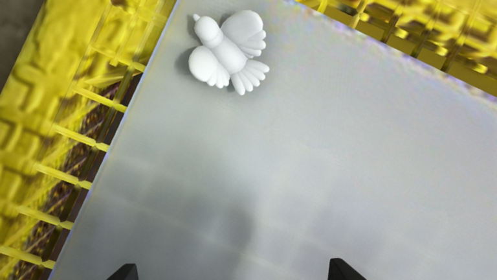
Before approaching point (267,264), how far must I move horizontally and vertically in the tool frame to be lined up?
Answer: The gripper should go 1.3 cm right and 2.6 cm down.
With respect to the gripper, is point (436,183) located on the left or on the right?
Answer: Hmm, right.
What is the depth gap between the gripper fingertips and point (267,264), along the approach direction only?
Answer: About 3.3 cm.
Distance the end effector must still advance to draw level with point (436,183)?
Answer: Point (436,183) is 4.3 cm ahead.
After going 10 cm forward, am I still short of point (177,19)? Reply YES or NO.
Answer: NO
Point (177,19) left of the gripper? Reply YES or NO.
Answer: YES
